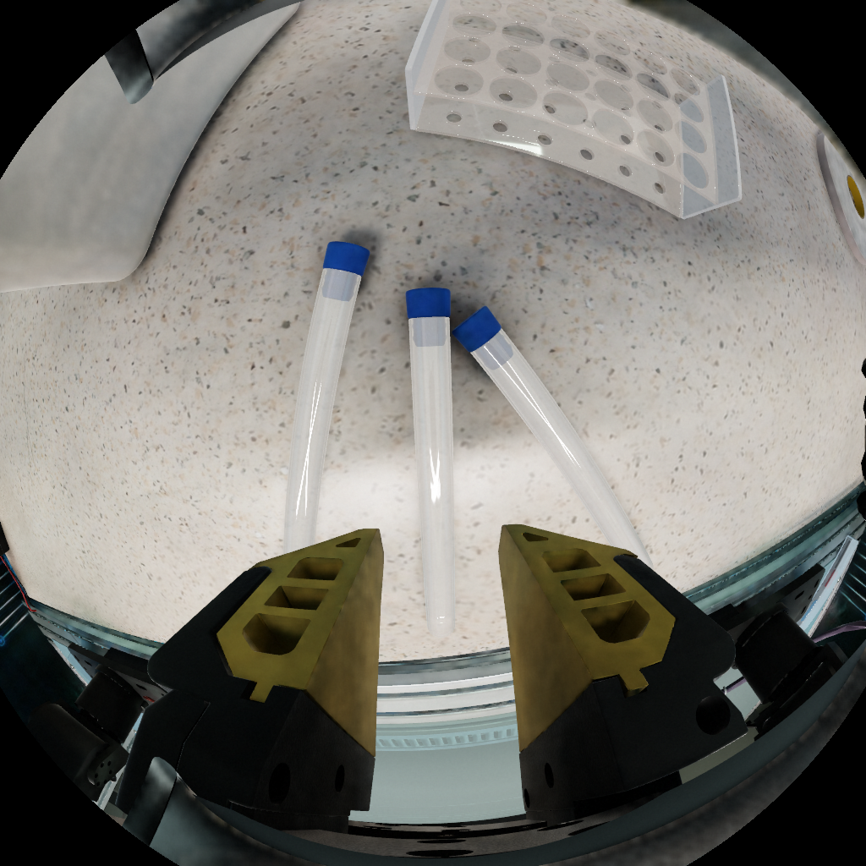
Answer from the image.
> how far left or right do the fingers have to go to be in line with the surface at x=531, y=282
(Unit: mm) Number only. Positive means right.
37
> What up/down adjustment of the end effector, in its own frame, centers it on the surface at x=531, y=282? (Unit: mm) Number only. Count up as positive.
68
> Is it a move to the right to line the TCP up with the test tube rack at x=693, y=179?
yes
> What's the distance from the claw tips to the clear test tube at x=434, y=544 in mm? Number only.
41
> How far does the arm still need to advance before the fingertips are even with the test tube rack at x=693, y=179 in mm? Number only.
66
